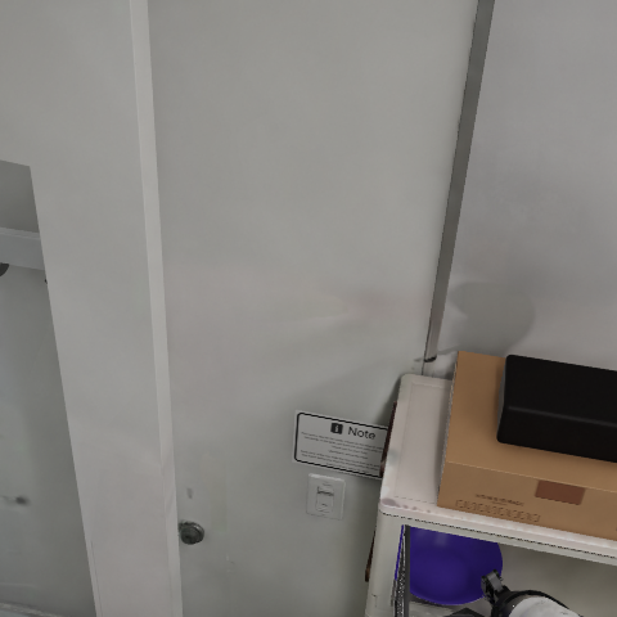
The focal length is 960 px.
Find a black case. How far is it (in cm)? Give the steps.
Position in the image: (567, 426)
Endpoints: (561, 453), (575, 364)
Size in the image = sqrt((575 - 561)**2 + (453 - 364)**2) = 90 px
Real size ~ 13.4 cm
Distance from the camera = focal length * real size / size in the image = 960 * 13.4 / 90 = 142.9 cm
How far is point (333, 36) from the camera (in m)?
1.342
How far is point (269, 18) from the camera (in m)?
1.349
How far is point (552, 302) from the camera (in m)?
1.504
